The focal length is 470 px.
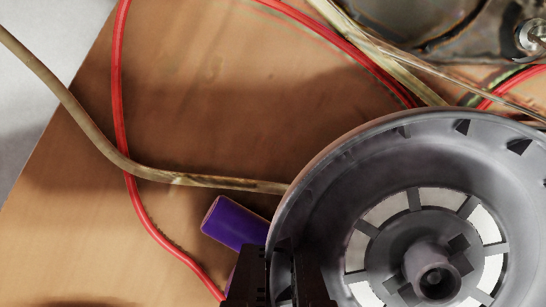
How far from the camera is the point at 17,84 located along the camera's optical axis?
0.532 meters

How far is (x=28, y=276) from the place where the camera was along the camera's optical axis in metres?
0.199

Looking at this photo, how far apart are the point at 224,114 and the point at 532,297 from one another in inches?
4.91

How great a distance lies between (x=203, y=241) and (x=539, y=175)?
0.126 meters

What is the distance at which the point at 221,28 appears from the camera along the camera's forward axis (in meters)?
0.173

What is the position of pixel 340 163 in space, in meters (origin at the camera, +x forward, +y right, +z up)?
(0.143, 0.021, -0.003)

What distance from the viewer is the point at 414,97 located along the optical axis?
181mm

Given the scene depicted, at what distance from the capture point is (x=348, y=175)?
0.474 ft

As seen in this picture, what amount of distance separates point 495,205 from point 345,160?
0.156ft

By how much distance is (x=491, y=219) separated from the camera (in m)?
0.145

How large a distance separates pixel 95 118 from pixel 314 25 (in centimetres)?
9.1

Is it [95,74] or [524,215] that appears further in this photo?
[95,74]

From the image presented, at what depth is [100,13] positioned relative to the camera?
513 mm

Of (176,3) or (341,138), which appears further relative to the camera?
(176,3)

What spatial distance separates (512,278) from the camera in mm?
149

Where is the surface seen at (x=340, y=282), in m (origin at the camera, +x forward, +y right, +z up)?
(0.150, 0.022, -0.041)

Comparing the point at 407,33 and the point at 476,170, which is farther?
the point at 407,33
